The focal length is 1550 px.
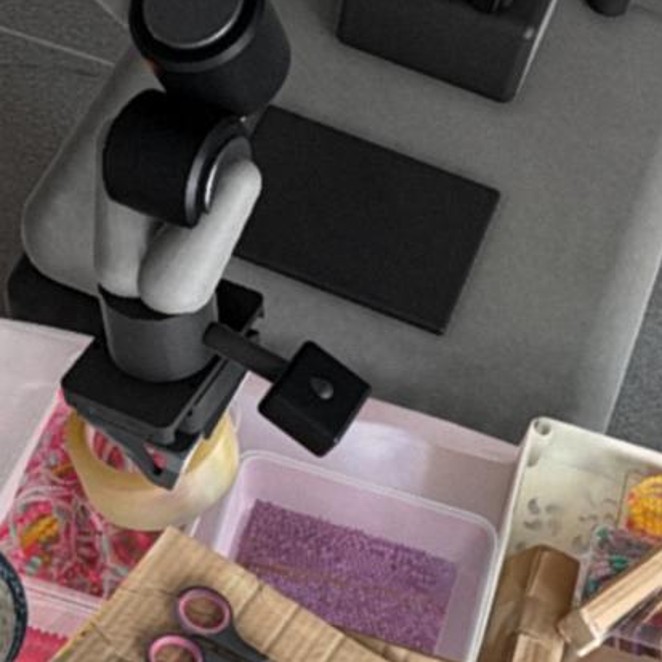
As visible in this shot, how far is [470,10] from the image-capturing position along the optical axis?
3.997 ft

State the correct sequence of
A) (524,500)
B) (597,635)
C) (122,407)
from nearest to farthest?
(122,407) < (597,635) < (524,500)

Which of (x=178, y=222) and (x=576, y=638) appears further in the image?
(x=576, y=638)

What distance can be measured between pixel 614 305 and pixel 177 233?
53.9 cm

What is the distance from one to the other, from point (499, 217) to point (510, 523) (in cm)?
30.0

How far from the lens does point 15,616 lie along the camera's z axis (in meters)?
0.867

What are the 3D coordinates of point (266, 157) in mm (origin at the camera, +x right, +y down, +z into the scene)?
(-50, -133, 1202)

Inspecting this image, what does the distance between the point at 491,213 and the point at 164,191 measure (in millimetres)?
533

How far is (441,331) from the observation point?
1135 mm

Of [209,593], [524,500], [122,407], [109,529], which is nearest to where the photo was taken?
[122,407]

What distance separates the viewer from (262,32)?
2.286 feet

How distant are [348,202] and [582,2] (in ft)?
1.073

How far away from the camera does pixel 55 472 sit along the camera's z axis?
991 millimetres

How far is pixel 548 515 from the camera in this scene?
3.460 ft

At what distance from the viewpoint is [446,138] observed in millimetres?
1249

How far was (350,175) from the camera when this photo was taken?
1.204m

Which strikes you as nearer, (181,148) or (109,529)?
(181,148)

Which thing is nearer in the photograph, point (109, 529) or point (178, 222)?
point (178, 222)

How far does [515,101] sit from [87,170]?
1.175 feet

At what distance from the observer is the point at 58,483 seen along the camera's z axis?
39.10 inches

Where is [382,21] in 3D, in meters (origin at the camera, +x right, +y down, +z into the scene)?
(0.041, -0.248, 1.255)

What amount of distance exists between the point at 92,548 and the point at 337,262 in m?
0.305

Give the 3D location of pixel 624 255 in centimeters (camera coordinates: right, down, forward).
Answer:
(22.8, -5.8, 120.8)
